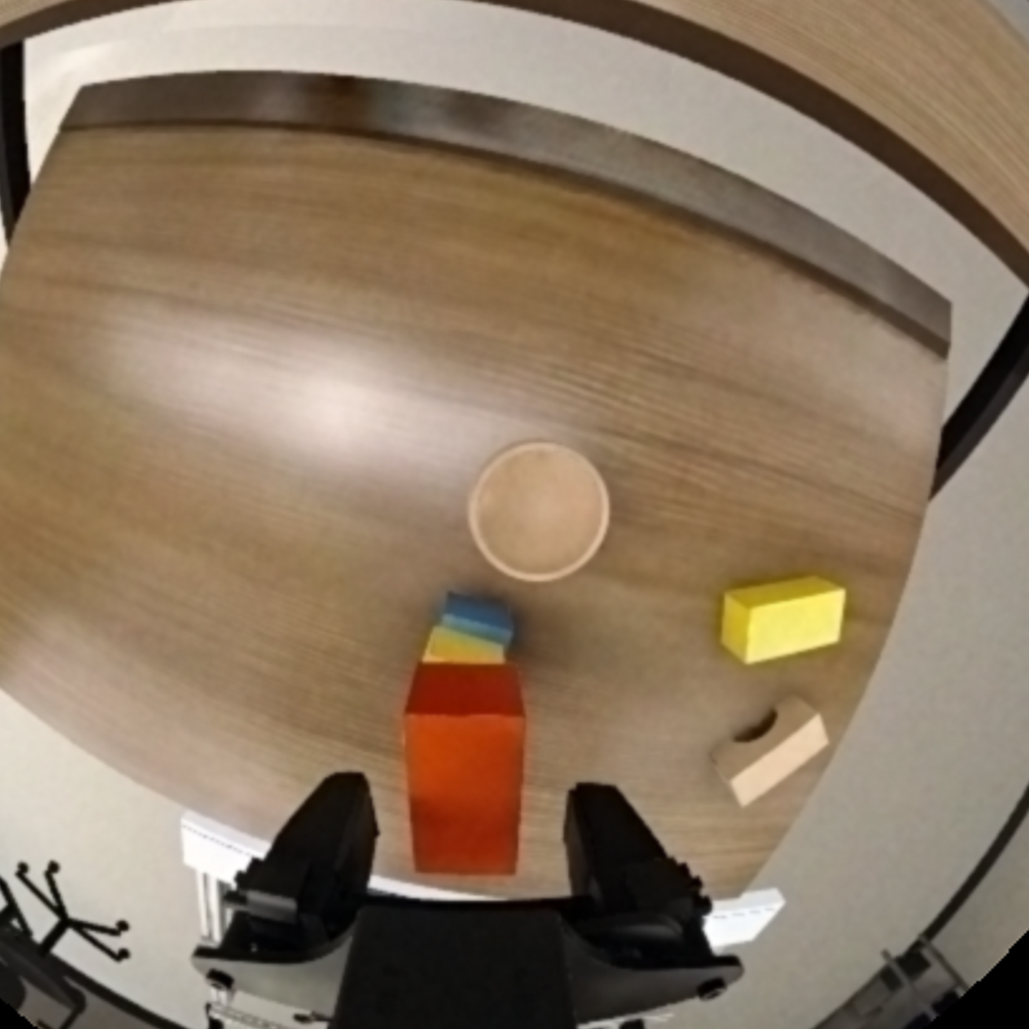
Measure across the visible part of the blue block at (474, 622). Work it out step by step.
Actual span ≈ 3.1 cm
Opposite edges: (441, 611), (512, 635)
Apparent span = √((512 − 441)² + (635 − 611)²) = 75 px
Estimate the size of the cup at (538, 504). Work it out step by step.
Actual span ≈ 4.9 cm
Opposite edges: (538, 437), (538, 581)
Apparent span = 581 − 437 = 144 px
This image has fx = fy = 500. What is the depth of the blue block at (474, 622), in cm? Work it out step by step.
Depth = focal length × actual span / apparent span = 500 × 3.1 / 75 = 20.7 cm
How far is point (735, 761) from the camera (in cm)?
21.1
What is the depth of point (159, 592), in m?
0.223
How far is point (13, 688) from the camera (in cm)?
22.5
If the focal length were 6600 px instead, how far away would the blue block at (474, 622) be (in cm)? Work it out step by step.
Depth = focal length × actual span / apparent span = 6600 × 3.1 / 75 = 272.8 cm
